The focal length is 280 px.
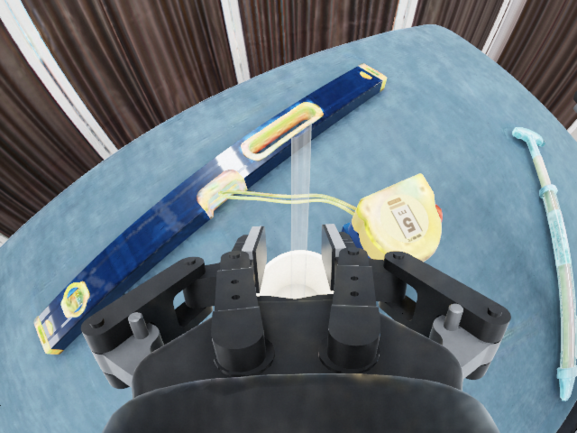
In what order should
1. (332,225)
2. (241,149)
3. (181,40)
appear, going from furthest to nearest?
(181,40) → (241,149) → (332,225)

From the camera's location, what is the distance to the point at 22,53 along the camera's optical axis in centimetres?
30.2

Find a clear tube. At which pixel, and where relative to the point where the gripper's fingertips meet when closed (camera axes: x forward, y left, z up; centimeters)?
(299, 140), offset (-1.3, -0.3, 5.6)

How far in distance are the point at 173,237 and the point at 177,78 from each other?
62.4 centimetres

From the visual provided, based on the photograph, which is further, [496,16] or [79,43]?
[496,16]

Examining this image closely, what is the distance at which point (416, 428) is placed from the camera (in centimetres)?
1.9

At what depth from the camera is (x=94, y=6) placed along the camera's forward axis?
0.37 m

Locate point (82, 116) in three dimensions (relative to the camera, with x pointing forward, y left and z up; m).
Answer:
(0.515, 0.498, 0.241)

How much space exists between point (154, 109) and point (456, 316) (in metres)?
0.83

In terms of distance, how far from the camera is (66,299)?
23.6 cm

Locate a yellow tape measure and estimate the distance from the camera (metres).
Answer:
(409,216), 0.197 metres

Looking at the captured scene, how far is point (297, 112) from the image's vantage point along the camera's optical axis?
332mm

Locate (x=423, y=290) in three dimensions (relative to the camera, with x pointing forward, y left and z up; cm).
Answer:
(8.7, -4.7, -2.6)

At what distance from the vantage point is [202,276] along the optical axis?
0.11 m

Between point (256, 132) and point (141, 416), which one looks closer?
point (141, 416)

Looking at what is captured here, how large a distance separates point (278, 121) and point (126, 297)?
0.28 meters

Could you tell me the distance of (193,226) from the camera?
0.926ft

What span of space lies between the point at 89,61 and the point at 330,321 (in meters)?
0.71

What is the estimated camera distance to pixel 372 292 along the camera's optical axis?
0.248 feet
